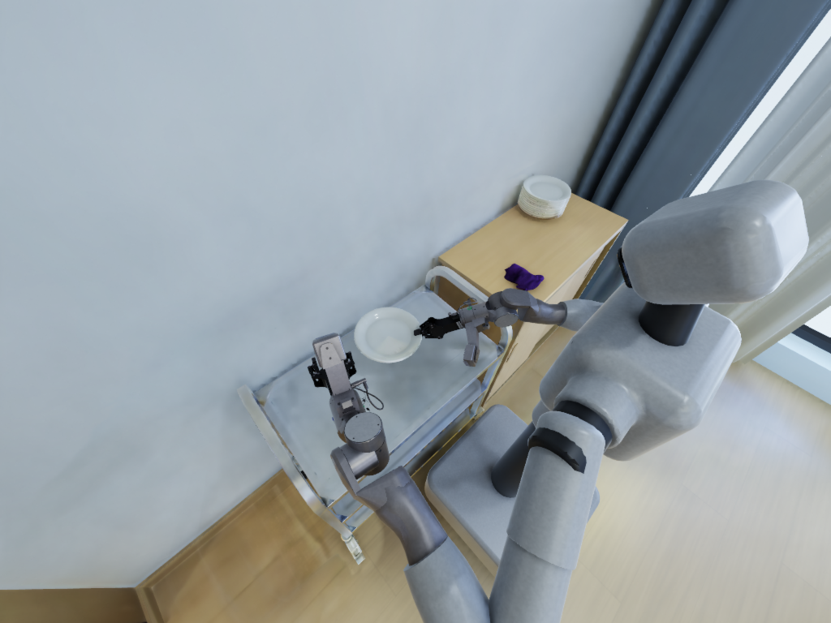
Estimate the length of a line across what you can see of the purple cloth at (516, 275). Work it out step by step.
Real size ≈ 13.1 cm
Opposite edges: (504, 270), (538, 285)
Size in the image = √((538 - 504)² + (285 - 270)²) = 37 px
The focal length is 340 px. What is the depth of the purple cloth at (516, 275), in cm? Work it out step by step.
Depth = focal length × real size / size in the image = 340 × 13.1 / 37 = 120.4 cm
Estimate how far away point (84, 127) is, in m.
0.452
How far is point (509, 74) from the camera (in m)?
0.987
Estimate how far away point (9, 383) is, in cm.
56.4
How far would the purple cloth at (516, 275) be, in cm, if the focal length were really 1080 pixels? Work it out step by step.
Depth = focal length × real size / size in the image = 1080 × 13.1 / 37 = 382.4 cm
